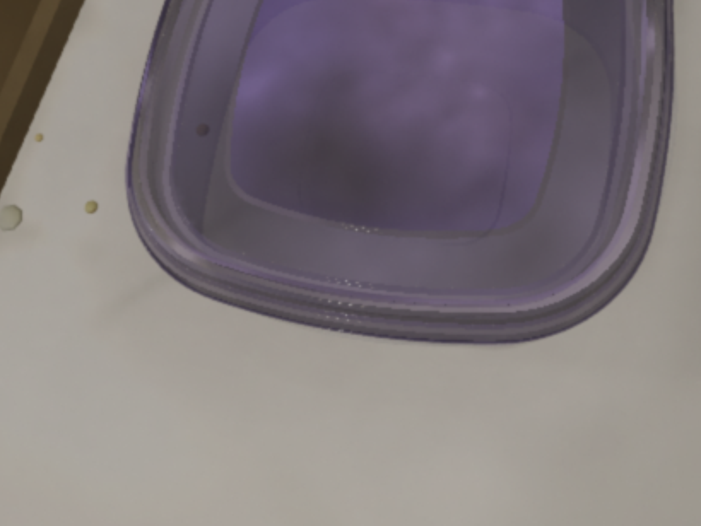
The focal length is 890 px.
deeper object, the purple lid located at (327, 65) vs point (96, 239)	Point (96, 239).
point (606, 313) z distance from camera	31.9 centimetres.
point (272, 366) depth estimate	32.5 centimetres.
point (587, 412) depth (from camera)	30.9 centimetres.
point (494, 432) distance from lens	31.0 centimetres.
